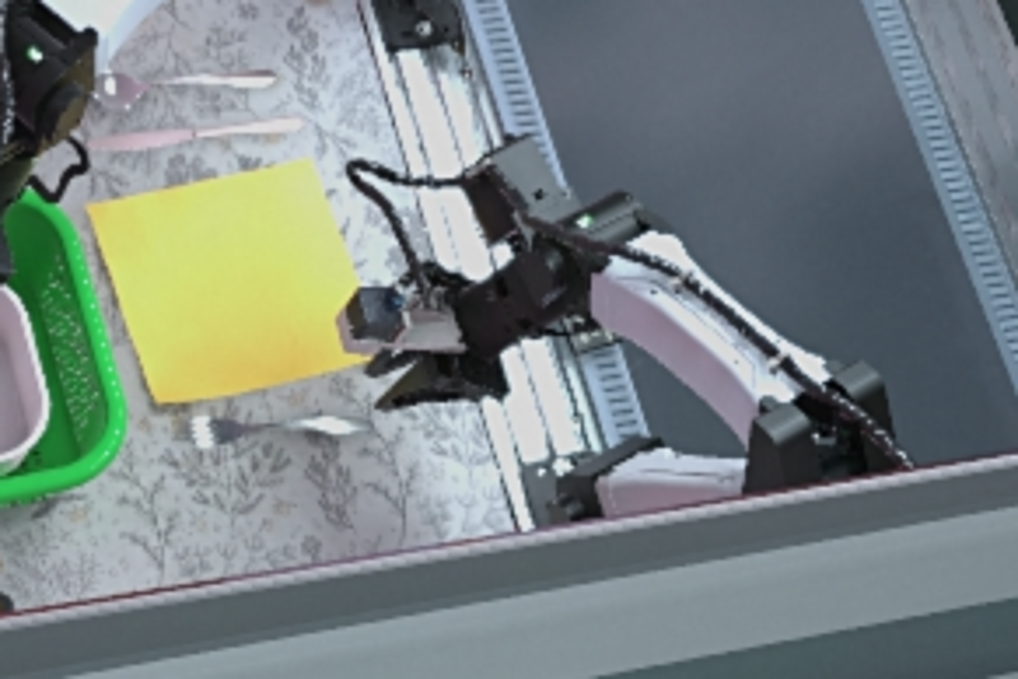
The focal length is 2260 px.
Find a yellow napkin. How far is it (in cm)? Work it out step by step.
Location: (253, 309)
Edge pixels: (122, 307), (349, 257)
Apparent span = √((349 - 122)² + (307 - 257)²) = 232 px
Physical span ≈ 20.0 cm
Depth = focal length × physical span / apparent span = 2260 × 20.0 / 232 = 194.8 cm
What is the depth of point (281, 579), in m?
0.75
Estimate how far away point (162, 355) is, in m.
1.85
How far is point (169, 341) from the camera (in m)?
1.85
